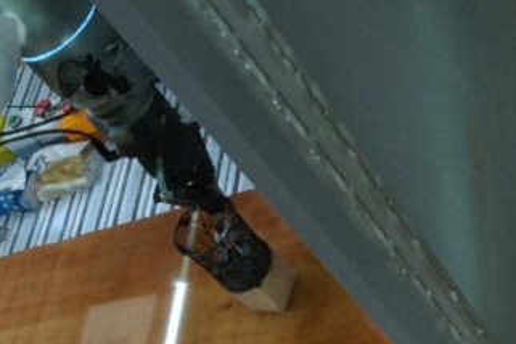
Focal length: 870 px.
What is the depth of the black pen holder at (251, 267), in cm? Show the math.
Actual size ≈ 7.8 cm
Edge pixels: (202, 267), (246, 223)
Size in pixels = √((246 − 202)² + (267 − 223)²) = 62 px
Distance from the camera = focal length × actual size ÷ size in pixels = 870 × 7.8 ÷ 62 = 109.5 cm
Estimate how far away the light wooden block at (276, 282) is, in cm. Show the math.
Actual size ≈ 7.8 cm
Edge pixels: (253, 310), (290, 267)
Size in pixels = √((290 − 253)² + (310 − 267)²) = 57 px
Distance from the camera = focal length × actual size ÷ size in pixels = 870 × 7.8 ÷ 57 = 119.1 cm
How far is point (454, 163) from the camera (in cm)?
104.2
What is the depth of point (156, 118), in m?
0.991
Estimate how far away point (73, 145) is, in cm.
159.5
